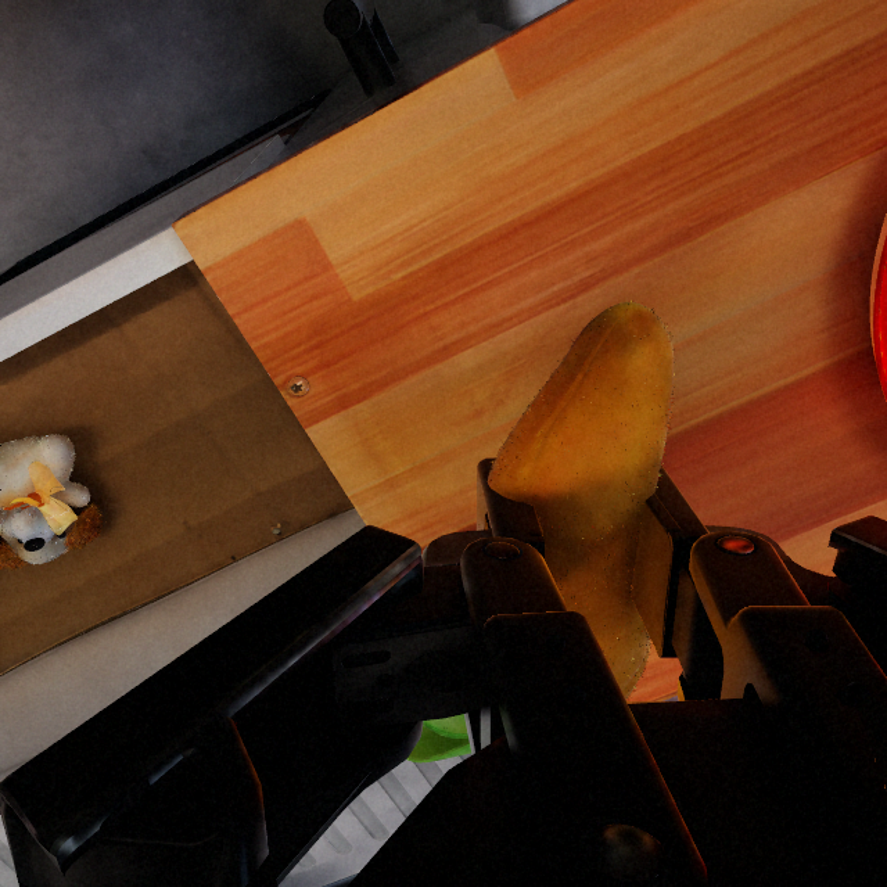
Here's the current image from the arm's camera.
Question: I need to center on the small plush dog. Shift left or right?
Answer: Left.

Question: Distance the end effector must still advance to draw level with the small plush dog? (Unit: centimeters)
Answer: 18.1 cm.

